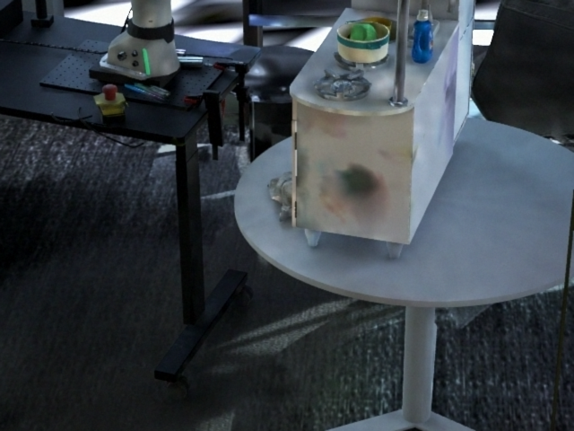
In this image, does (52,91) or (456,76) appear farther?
(52,91)

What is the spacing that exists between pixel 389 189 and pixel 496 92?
1.569m

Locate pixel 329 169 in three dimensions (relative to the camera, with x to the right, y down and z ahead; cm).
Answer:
(10.3, -11.1, 384.4)

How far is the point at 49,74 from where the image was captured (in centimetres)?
451.6

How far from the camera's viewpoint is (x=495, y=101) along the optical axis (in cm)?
533.0

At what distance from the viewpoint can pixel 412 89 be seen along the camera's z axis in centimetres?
374.3

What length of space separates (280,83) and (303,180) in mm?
1802

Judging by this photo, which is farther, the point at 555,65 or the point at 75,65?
the point at 555,65

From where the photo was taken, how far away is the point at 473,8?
4.326m

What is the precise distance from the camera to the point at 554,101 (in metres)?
5.308

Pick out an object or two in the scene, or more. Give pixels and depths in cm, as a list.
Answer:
- toy pot [380, 46]: 376.8 cm
- blue bottle [418, 51]: 383.8 cm
- stop button [107, 107]: 427.4 cm

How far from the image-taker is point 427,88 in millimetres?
3813

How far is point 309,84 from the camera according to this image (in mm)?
3767

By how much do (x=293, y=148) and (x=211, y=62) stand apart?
2.702 feet

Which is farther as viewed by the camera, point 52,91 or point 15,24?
point 15,24

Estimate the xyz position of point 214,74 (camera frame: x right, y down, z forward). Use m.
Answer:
(-0.204, -0.400, 4.520)

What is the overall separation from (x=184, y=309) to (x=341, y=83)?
1310 mm

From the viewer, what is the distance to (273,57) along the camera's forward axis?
5831 mm
